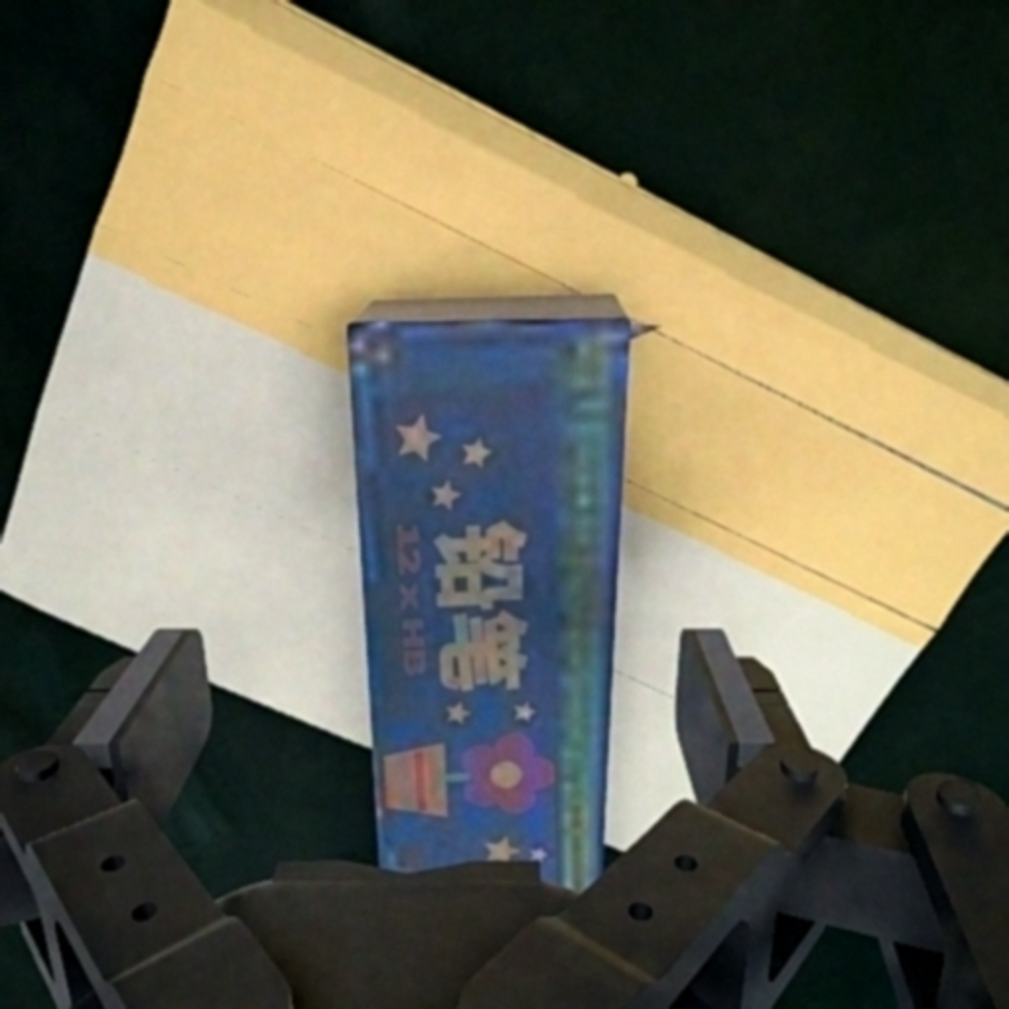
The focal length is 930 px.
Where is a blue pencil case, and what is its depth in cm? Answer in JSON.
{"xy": [525, 594], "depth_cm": 19.6}
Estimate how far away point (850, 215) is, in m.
0.201
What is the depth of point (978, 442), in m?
0.211
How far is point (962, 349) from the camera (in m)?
0.211
